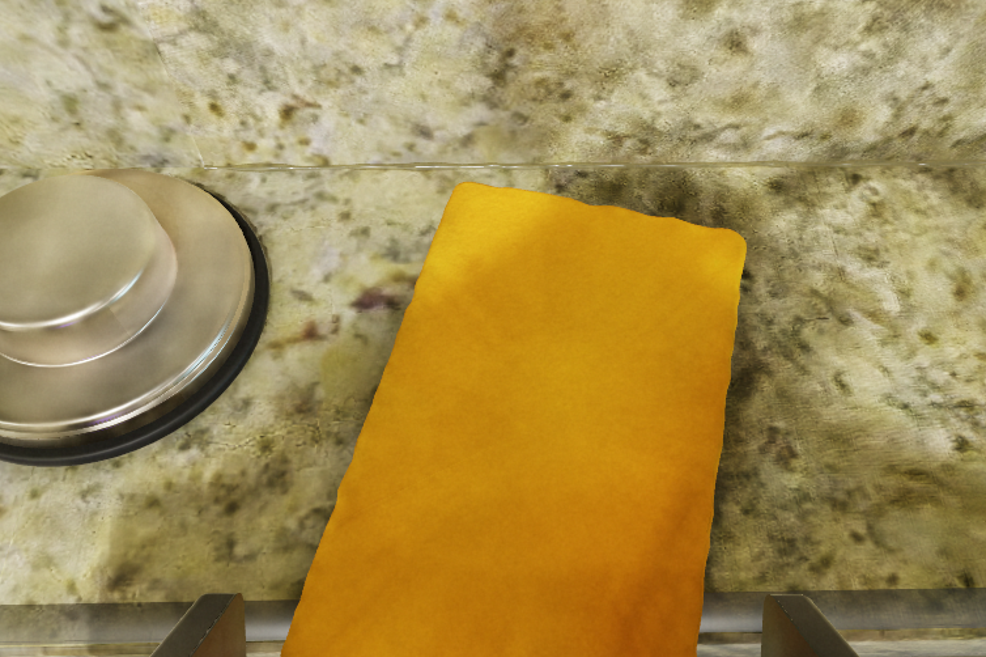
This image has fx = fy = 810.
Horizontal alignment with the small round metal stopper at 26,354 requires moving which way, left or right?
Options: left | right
left
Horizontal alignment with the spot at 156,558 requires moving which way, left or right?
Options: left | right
left
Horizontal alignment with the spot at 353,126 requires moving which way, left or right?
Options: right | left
left
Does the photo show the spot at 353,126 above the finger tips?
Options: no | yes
yes
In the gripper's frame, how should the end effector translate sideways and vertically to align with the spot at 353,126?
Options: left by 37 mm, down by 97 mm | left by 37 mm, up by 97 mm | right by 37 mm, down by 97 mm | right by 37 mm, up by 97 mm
left by 37 mm, up by 97 mm
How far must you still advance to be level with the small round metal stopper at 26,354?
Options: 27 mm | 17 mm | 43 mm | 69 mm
27 mm
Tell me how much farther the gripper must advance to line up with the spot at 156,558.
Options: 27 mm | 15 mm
15 mm
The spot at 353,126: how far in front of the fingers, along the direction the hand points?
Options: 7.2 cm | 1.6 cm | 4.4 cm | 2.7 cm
7.2 cm
